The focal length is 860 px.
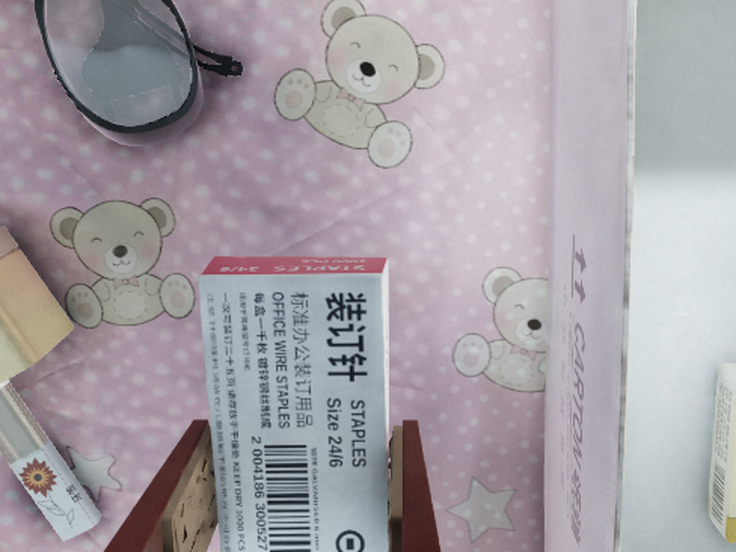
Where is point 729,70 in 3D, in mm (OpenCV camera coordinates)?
(144, -82, 337)

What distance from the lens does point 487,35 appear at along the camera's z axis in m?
0.342

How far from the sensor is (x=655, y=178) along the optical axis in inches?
13.77

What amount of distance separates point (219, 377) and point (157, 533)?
3.5cm

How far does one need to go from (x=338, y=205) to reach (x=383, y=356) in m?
0.193

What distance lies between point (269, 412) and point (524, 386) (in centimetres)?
22.1

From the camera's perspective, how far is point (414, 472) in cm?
17.1

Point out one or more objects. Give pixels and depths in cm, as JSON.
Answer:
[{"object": "square tin", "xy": [2, 299], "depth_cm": 33.4}, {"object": "black glasses", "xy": [92, 38], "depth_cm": 32.3}, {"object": "clear plastic container", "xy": [17, 436], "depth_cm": 38.1}]

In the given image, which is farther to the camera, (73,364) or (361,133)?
(73,364)

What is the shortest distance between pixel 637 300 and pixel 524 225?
0.192 ft

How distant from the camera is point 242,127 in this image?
35.2 centimetres

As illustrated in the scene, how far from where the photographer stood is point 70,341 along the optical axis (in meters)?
0.384

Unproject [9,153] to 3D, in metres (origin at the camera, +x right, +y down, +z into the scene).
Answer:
(-0.148, -0.051, 0.361)

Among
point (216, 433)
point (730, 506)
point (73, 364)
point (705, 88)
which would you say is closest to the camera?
point (216, 433)

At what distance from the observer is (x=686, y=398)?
0.375m

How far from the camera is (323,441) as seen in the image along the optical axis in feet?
0.599

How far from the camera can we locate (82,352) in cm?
38.5

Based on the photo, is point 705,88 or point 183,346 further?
point 183,346
